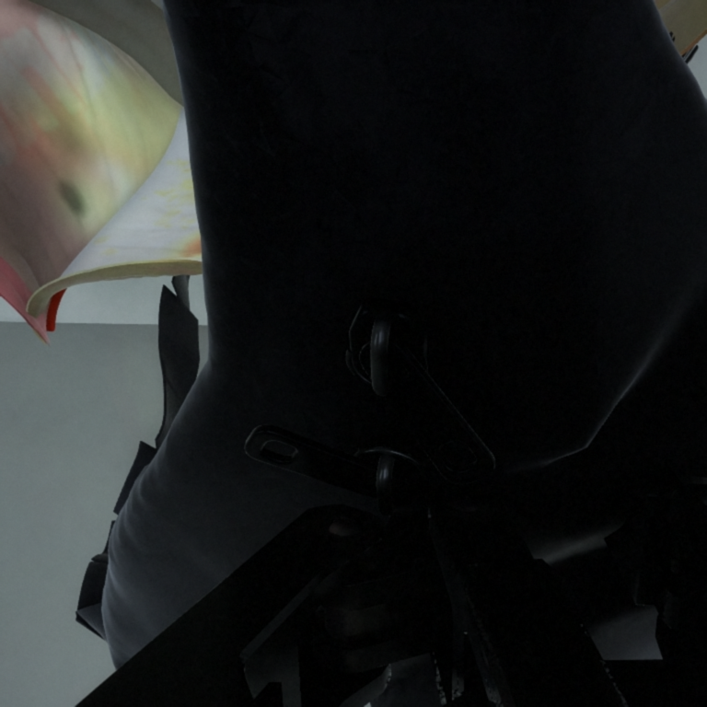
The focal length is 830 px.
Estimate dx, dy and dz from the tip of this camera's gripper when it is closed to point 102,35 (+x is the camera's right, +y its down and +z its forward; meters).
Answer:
(-0.170, -0.190, 0.268)

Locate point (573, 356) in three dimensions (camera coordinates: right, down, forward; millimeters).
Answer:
(30, 0, 111)

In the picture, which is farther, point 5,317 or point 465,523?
point 5,317

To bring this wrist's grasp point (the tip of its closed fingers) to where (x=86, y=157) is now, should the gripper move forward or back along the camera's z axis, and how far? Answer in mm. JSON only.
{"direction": "forward", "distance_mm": 294}

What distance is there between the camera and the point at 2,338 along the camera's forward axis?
2.522ft

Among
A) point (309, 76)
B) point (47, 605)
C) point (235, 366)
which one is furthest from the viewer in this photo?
point (47, 605)

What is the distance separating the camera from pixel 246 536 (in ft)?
0.583

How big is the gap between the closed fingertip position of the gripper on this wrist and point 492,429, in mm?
56

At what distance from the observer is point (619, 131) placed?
0.326 feet

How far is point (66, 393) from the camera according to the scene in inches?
27.72

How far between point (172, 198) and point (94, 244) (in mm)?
54

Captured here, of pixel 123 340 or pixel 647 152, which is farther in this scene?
pixel 123 340

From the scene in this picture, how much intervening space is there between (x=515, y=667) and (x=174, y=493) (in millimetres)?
111

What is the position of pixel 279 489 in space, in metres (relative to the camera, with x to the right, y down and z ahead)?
(-0.014, 0.025, 0.153)

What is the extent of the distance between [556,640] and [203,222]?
69 mm

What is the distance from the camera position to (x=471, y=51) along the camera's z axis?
8.3 cm

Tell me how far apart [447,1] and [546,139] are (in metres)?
0.020

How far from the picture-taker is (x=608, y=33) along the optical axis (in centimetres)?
9.1

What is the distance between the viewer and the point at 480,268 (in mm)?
100

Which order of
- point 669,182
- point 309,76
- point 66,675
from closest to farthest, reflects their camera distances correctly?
point 309,76, point 669,182, point 66,675

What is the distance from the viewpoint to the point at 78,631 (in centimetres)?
53.7

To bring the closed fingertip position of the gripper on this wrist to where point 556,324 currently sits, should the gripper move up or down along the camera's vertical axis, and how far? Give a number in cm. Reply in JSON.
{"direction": "up", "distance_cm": 2.5}

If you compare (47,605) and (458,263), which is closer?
(458,263)

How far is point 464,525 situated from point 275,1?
7.4cm

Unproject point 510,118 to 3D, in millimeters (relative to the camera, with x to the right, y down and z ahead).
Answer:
(17, -25, 88)

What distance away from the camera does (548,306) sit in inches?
4.12
